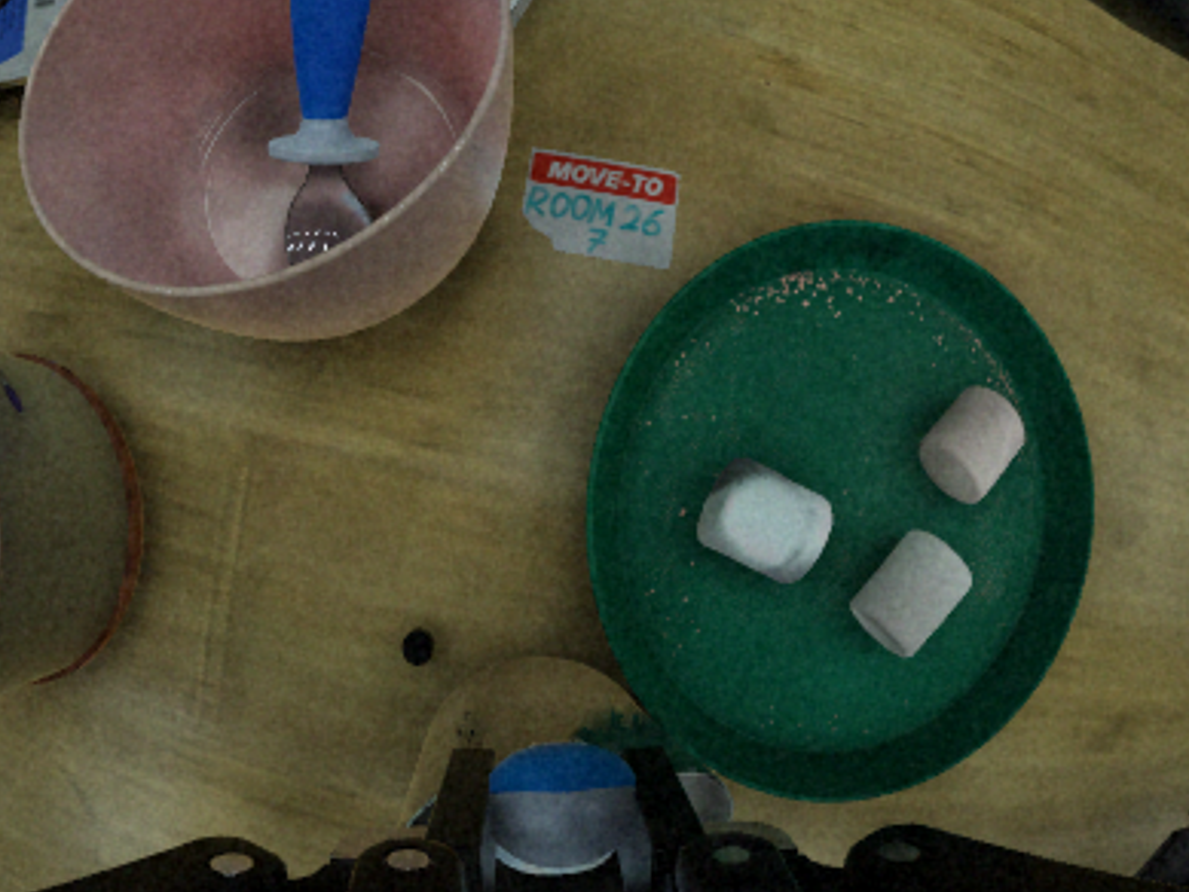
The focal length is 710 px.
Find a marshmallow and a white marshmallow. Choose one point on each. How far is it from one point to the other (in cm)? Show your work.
Marshmallow: at (884, 603), depth ~ 18.8 cm
White marshmallow: at (744, 508), depth ~ 18.5 cm
Offset in the image plane ~ 5.6 cm
Depth offset = 18.8 - 18.5 = 0.3 cm
Straight-line distance = sqrt(offset in the image plane**2 + depth offset**2) = sqrt(5.6**2 + 0.3**2) = 5.6 cm
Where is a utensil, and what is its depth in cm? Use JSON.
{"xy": [536, 832], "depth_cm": 8.5}
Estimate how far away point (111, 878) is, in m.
0.053
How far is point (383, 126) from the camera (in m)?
0.221
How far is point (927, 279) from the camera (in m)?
0.217
